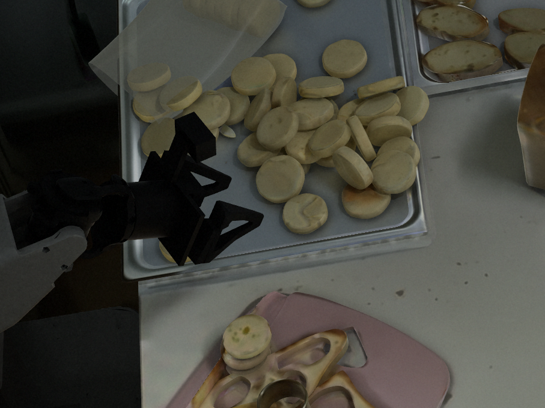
The baguette slice at pixel (466, 24) is how far from the translucent plastic bag at pixel (172, 46)? No need to be exact.
Approx. 0.3 m.
Now determine: the bread round at pixel (387, 179) or the spot at (3, 291), which is farther from the camera?
The bread round at pixel (387, 179).
From where this photo was taken, how far away is the spot at (438, 83)? No need to be exact.
Approx. 2.3 m.
Measure the bread round at pixel (387, 179) to the spot at (395, 398), straight line. No need to be exact.
Approx. 0.3 m.
What's the camera's distance to the translucent plastic bag at pixel (172, 46)? No need to be exact.
Approx. 2.3 m.
For this image, determine the depth of the baguette slice at pixel (466, 24). No need to be exact.
Approx. 2.3 m.
